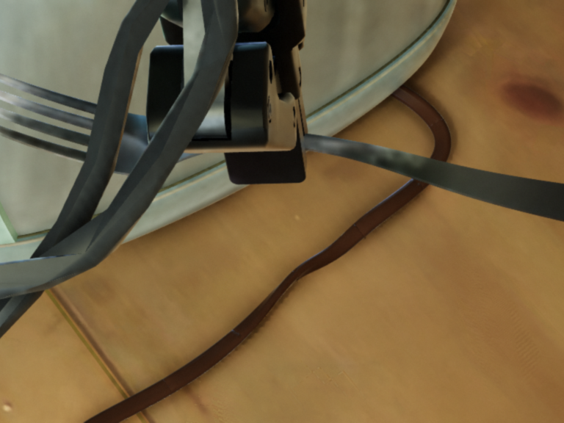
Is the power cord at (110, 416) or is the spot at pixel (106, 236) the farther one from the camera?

the power cord at (110, 416)

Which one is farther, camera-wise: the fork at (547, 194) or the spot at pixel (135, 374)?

the spot at pixel (135, 374)

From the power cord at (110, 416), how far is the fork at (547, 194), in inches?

9 in

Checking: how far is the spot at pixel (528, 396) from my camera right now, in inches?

27 in

